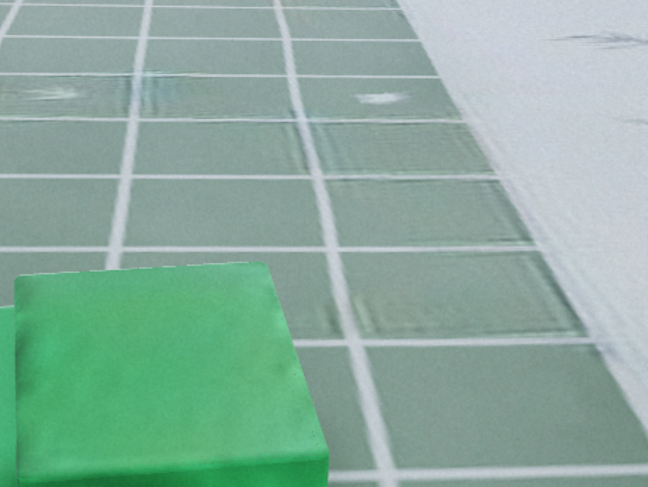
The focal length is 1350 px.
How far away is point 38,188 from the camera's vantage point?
0.339m

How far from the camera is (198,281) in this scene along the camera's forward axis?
218mm

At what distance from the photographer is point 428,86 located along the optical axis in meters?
0.435

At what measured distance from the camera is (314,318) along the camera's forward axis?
0.275m

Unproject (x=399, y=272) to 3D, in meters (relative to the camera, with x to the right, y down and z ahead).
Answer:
(0.017, 0.006, 0.298)

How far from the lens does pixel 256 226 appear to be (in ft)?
1.051

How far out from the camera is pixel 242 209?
1.083 ft

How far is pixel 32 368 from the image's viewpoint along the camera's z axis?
18.9 cm

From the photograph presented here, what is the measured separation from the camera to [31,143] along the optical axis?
370 millimetres

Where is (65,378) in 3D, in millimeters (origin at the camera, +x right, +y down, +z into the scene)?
(-36, 19, 186)

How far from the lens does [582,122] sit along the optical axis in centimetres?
40.4

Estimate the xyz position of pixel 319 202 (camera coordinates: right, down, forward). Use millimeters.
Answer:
(-1, -10, 336)
